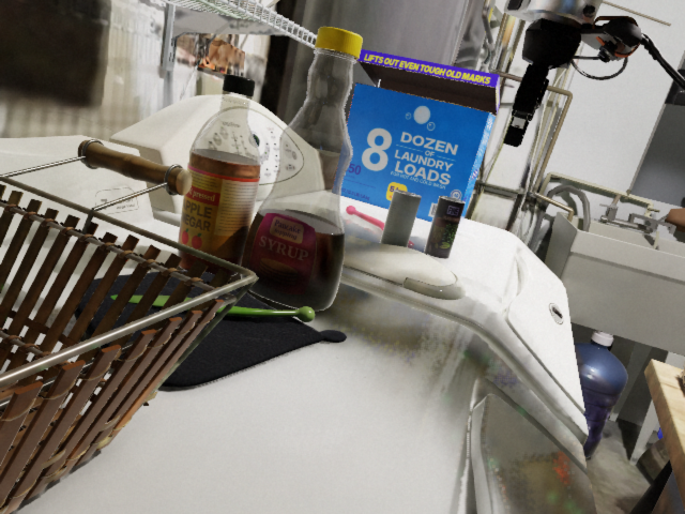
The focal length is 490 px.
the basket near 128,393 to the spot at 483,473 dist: 9.1 inches
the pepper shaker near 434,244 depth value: 29.6 inches
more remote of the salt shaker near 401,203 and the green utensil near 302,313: the salt shaker
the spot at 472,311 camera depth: 21.9 inches
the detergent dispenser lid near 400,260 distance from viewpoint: 25.1 inches
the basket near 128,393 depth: 8.7 inches
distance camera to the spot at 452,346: 18.2 inches
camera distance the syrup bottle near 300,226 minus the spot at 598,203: -69.2 inches
